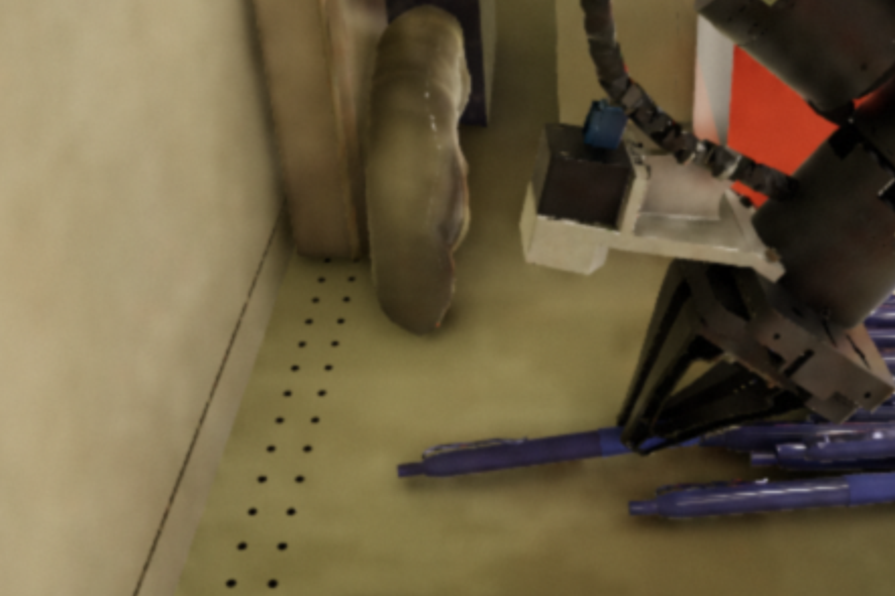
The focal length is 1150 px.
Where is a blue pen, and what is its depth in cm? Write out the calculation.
Pixel: (578, 447)
Opposite edges: (398, 467), (620, 439)
Apparent size = √((620 − 398)² + (467 − 439)²) = 224 px
Real size ≈ 9.5 cm
Distance from the camera = focal length × real size ÷ apparent size = 1150 × 9.5 ÷ 224 = 48.8 cm
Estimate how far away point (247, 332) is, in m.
0.570
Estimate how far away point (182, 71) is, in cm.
48.1
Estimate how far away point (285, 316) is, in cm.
61.4
